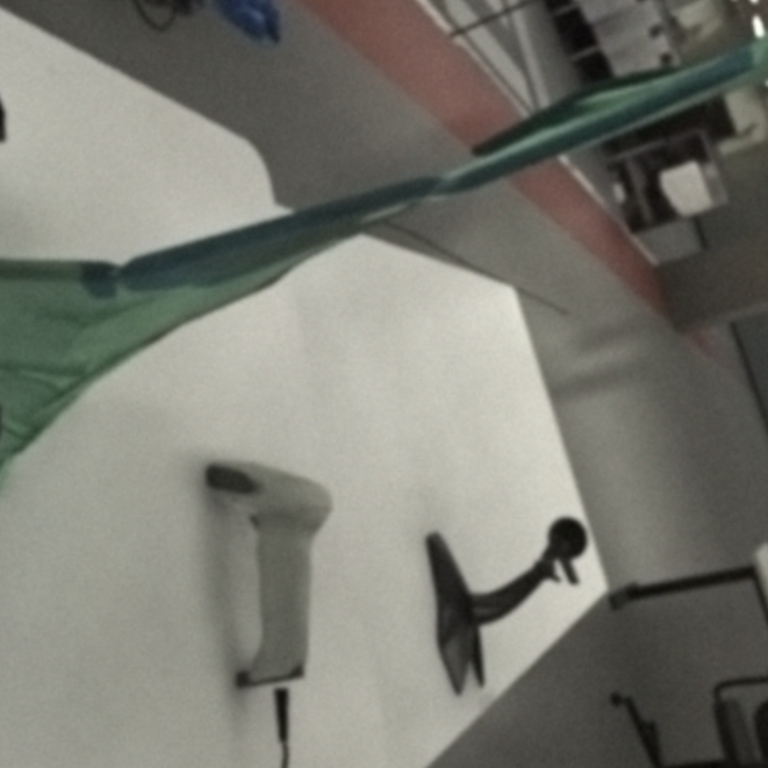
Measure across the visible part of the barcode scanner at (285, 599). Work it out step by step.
Physical span ≈ 14.6 cm
Endpoints: (266, 465), (297, 679)
Span in the image = sqrt((297 - 266)^2 + (679 - 465)^2) = 216 px
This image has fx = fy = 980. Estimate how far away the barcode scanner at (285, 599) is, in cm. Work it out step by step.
Distance from the camera = focal length * physical span / span in the image = 980 * 14.6 / 216 = 66.2 cm
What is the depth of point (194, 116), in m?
0.915
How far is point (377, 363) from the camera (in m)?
1.232
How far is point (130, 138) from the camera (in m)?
0.803
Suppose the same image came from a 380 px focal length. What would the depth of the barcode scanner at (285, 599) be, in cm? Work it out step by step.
Distance from the camera = focal length * physical span / span in the image = 380 * 14.6 / 216 = 25.7 cm
